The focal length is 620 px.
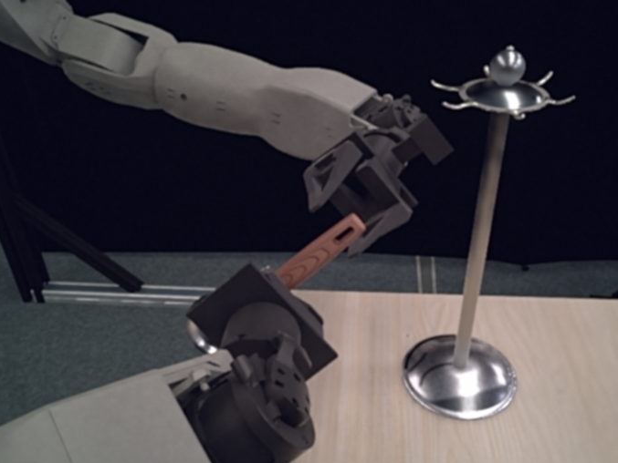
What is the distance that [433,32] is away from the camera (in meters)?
1.584

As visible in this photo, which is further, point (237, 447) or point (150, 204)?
point (150, 204)

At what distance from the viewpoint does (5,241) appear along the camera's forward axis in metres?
1.818

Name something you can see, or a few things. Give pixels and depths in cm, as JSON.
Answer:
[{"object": "steel utensil stand", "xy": [440, 375], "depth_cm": 78.5}]

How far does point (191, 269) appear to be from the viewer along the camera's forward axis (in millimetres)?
2060

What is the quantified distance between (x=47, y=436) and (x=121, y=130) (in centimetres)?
169.0

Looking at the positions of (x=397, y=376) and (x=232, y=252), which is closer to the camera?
(x=397, y=376)

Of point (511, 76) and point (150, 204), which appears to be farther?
point (150, 204)

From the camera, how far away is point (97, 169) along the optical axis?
1.942m

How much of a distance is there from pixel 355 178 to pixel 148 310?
1.383 metres

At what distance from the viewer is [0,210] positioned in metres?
1.779

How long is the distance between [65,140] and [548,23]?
1.392m

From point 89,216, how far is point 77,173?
0.160 meters

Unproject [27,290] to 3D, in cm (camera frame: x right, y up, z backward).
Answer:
(-86.3, -18.1, -193.7)

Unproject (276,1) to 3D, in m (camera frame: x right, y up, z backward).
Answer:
(-0.083, 0.586, -1.578)

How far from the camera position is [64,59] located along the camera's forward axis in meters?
0.874

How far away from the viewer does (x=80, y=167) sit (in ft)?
6.328

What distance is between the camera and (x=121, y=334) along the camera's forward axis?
5.939 feet
